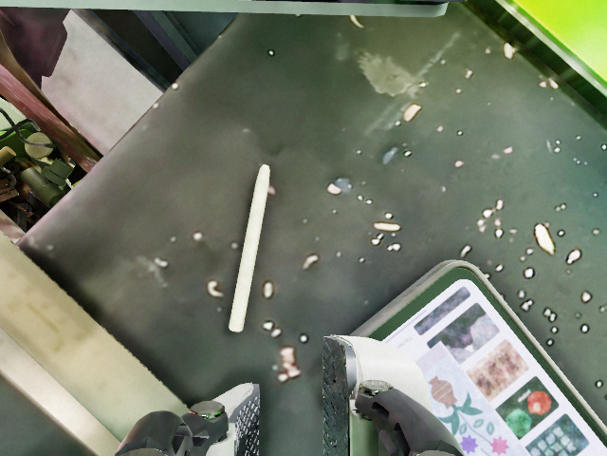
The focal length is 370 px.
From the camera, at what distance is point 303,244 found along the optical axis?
164 mm

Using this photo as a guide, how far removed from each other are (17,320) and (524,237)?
221 millimetres

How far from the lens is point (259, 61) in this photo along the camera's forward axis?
169 mm

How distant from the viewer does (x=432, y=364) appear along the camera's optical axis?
153 mm

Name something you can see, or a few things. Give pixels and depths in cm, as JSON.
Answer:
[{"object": "thin off-white stick", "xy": [259, 213], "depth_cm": 15.8}]

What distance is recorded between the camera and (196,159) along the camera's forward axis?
6.47 inches

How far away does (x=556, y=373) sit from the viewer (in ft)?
0.504

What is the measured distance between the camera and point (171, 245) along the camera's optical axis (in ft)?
0.529

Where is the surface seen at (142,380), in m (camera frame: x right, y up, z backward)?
(-0.067, -0.063, -0.152)

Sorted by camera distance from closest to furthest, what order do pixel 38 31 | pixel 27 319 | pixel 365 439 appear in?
pixel 365 439
pixel 27 319
pixel 38 31

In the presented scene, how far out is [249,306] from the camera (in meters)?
0.161

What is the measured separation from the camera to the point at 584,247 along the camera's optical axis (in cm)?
16.9

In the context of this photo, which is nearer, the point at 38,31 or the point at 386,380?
the point at 386,380

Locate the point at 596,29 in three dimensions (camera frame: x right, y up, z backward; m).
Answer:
(0.128, 0.086, -0.168)

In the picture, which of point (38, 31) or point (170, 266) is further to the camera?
point (38, 31)

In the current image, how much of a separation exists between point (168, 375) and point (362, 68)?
161 millimetres

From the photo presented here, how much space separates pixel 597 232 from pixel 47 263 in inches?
9.54

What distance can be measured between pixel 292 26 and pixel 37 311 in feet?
0.548
